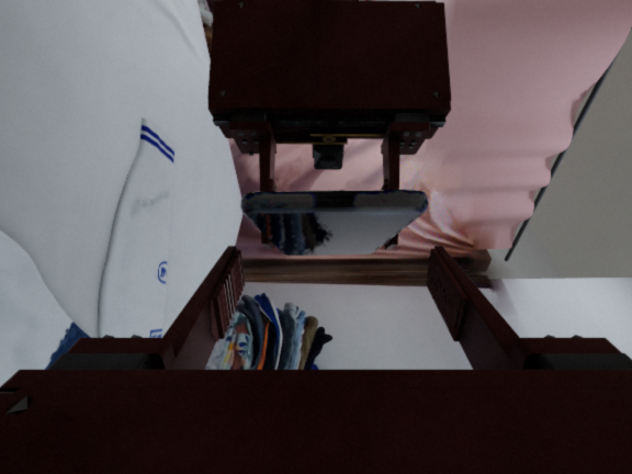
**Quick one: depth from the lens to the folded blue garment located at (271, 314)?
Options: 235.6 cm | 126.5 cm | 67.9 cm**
126.5 cm

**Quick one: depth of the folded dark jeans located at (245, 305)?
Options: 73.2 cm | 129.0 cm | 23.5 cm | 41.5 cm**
129.0 cm

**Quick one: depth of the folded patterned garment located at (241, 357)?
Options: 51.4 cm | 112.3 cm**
112.3 cm

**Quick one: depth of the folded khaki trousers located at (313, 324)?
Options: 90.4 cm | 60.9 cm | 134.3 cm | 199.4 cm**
134.3 cm

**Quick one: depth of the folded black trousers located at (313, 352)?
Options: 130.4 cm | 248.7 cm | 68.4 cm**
130.4 cm

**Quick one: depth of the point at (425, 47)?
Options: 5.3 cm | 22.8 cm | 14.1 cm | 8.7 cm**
22.8 cm

